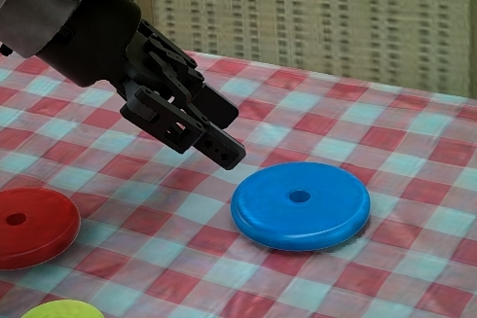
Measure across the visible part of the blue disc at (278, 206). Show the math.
Actual size ≈ 10.7 cm
Opposite edges: (229, 206), (370, 206)
Size in pixels = 370 − 229 = 141 px
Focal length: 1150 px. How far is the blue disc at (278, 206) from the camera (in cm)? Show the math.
Depth = focal length × actual size / size in pixels = 1150 × 10.7 / 141 = 87.3 cm
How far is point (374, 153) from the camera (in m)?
0.966
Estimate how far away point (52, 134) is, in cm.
104.1
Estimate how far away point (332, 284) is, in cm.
82.2
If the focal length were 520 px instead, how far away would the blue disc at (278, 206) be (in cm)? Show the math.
Depth = focal length × actual size / size in pixels = 520 × 10.7 / 141 = 39.5 cm
